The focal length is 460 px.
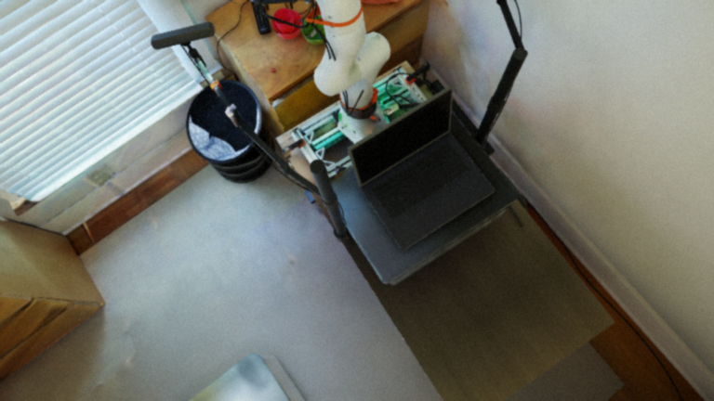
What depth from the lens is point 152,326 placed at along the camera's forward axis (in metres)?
2.313

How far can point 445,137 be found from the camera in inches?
59.37

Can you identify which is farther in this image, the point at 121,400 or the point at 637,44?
the point at 121,400

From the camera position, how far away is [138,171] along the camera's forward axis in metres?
2.459

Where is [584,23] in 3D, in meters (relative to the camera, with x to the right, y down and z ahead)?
(0.686, -0.534, 1.398)

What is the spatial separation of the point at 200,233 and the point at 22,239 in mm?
767

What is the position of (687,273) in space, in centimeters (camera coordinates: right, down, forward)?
(121.2, 26.8, 169.8)

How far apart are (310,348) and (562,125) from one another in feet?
4.937

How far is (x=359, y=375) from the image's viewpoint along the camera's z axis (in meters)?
2.194

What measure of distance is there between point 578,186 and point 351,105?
1.068 metres

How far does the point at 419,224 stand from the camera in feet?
4.686

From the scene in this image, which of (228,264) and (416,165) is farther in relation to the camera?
(228,264)

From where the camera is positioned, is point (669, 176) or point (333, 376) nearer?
point (669, 176)

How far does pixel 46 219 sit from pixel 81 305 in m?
0.498

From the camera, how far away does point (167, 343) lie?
2284 millimetres

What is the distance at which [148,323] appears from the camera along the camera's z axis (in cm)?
231.8

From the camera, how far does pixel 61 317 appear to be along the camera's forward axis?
83.72 inches
